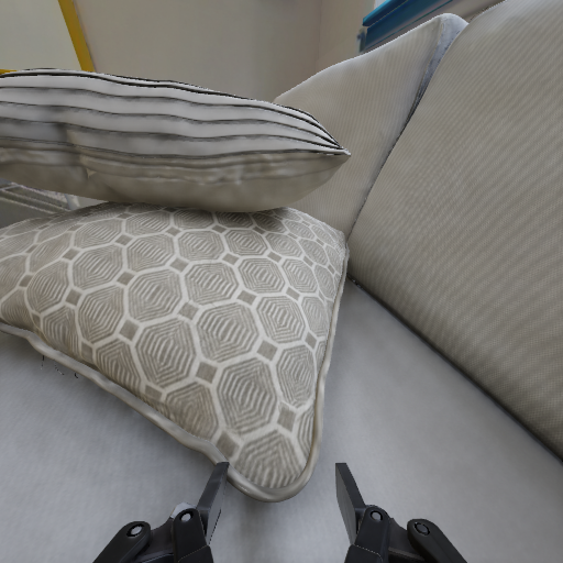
Taking depth into account, the patterned beige pillow at pixel (196,298) and point (99,368) are 0.091 m apart.
The 3D distance between point (554,36) and the small beige pillow at pixel (172,159) comes to 0.427 m.
As far as I can tell, point (363,228) is 0.447 m from the camera.
